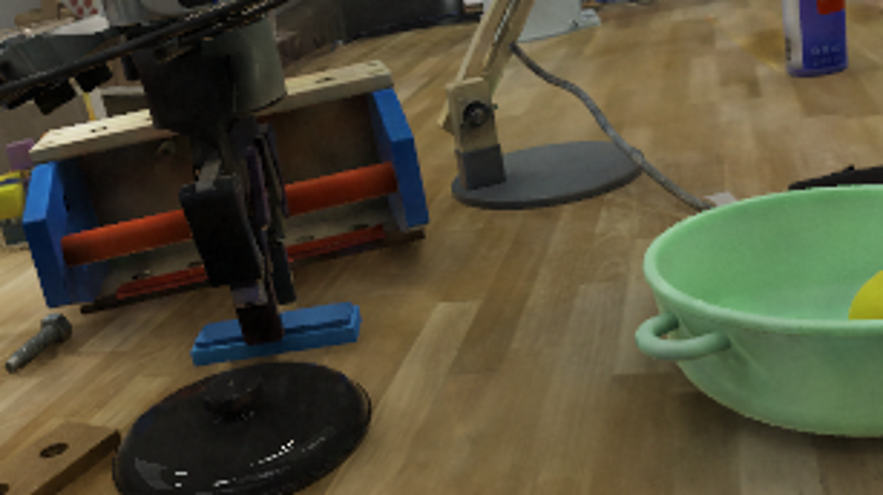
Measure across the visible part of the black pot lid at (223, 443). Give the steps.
Real span ≈ 12.2 cm
Edge pixels: (112, 481), (367, 396)
Span in pixels = √((367 - 112)² + (481 - 396)²) = 269 px
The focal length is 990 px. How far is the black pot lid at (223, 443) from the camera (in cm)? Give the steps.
Depth = focal length × real span / span in pixels = 990 × 12.2 / 269 = 44.9 cm
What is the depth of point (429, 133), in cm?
100.8
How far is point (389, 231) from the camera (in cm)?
69.5
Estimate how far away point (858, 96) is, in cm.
81.5
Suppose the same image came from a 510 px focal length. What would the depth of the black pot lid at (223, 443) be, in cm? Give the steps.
Depth = focal length × real span / span in pixels = 510 × 12.2 / 269 = 23.1 cm
